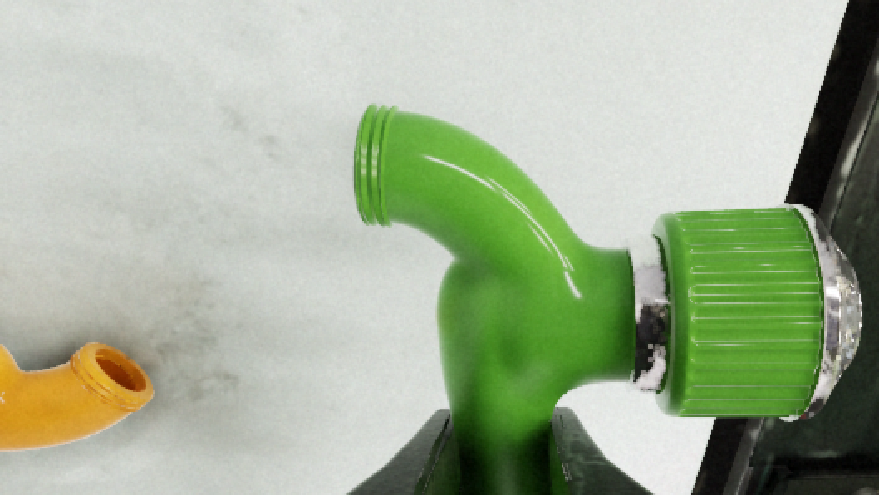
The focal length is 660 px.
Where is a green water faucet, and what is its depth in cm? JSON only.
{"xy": [668, 336], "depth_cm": 10.7}
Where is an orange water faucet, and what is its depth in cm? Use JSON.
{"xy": [93, 374], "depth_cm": 15.6}
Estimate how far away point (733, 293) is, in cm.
10.3
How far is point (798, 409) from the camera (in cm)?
11.3
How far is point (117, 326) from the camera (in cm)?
17.1
